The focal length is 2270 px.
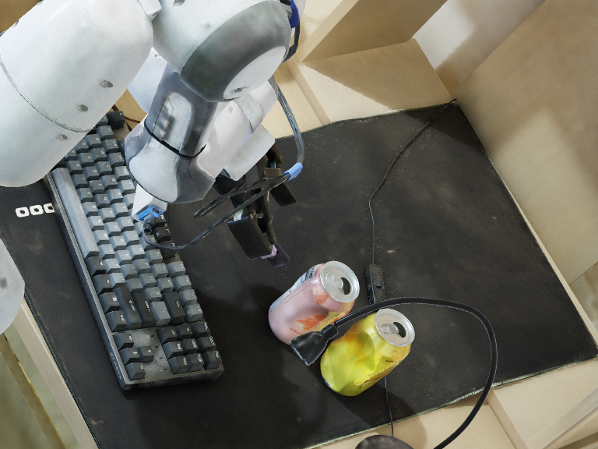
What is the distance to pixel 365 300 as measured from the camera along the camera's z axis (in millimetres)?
2826

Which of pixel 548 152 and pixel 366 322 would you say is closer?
pixel 366 322

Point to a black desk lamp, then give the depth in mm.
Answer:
[480,402], 2541 mm

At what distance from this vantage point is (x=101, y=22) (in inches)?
73.98

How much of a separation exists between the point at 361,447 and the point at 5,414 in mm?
508

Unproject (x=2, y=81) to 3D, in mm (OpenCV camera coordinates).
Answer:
(-249, -120, 1907)

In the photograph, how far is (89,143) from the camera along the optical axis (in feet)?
8.77

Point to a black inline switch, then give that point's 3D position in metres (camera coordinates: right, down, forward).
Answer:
(373,272), at (0.093, 0.060, 2.835)

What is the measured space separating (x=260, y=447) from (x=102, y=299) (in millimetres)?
249

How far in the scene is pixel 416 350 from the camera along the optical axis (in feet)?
9.27

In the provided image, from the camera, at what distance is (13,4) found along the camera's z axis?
2776mm

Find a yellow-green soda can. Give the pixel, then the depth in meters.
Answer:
[348, 371], 2.679 meters

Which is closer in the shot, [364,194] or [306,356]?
[306,356]

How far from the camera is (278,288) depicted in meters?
2.75

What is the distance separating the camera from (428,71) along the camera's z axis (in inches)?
122.79

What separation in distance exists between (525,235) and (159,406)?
69.3 centimetres

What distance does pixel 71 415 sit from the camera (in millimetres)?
2506

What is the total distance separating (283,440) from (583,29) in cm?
70.6

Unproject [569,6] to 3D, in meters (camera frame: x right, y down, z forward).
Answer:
(0.351, -0.282, 2.947)

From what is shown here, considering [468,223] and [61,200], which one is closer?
[61,200]
